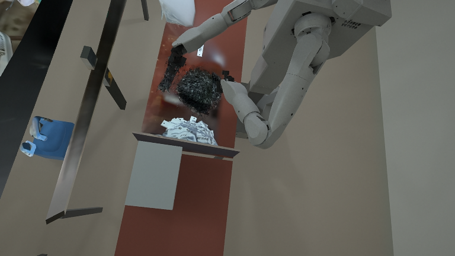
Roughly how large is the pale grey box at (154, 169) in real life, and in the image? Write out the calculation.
Real span ≈ 32.4 cm
Endpoints: (148, 207), (159, 143)
Apparent span = √((159 − 148)² + (207 − 143)²) = 65 px
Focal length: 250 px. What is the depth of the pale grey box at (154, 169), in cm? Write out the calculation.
Distance = focal length × real span ÷ apparent span = 250 × 32.4 ÷ 65 = 124.6 cm
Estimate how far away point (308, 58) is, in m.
1.018
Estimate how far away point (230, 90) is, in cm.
130.9
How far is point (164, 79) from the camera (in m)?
1.687
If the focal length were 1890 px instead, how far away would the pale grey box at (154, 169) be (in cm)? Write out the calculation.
Distance = focal length × real span ÷ apparent span = 1890 × 32.4 ÷ 65 = 942.1 cm
